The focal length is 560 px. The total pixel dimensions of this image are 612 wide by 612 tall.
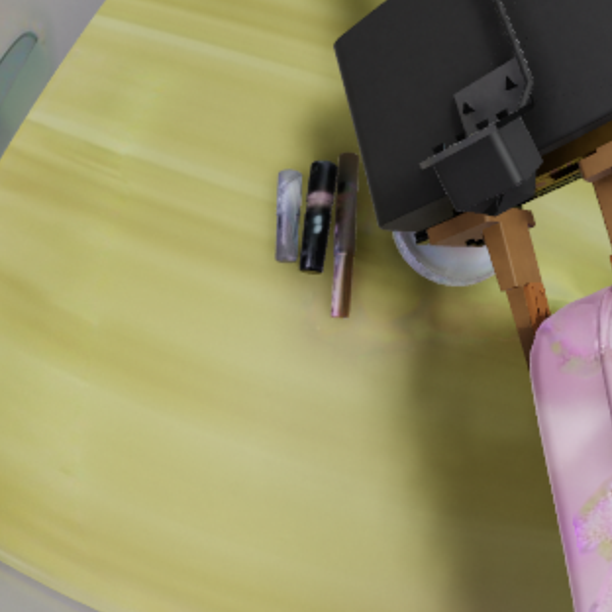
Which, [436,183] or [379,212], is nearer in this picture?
[436,183]

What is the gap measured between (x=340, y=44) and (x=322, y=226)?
0.104 meters

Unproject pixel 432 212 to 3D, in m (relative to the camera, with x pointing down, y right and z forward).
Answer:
(-0.035, 0.049, 0.210)

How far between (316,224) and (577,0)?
18.4 cm

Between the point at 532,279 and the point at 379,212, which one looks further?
the point at 379,212

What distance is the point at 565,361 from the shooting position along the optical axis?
0.155 metres

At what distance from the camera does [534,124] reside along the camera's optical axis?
159mm

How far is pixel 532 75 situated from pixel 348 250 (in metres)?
0.158

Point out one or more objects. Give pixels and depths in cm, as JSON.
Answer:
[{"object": "slim copper lip gloss tube", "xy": [342, 230], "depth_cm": 30.2}]

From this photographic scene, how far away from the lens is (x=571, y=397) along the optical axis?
15.3 centimetres

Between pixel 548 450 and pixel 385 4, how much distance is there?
0.178 m

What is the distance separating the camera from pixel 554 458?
15.6 cm

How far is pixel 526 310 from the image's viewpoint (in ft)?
0.605

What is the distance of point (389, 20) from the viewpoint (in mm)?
200

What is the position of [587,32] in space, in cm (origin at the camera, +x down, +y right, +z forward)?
(-7.8, 8.8, 14.0)

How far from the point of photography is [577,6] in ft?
0.461

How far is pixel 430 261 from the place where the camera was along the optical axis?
299mm
